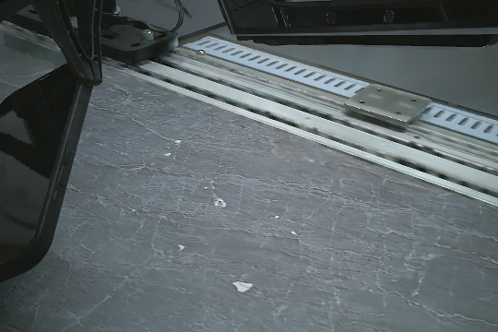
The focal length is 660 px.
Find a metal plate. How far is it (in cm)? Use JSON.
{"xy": [396, 105], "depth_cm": 55.4}
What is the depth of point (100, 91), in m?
0.574
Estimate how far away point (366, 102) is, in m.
0.556
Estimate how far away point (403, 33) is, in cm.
18.4
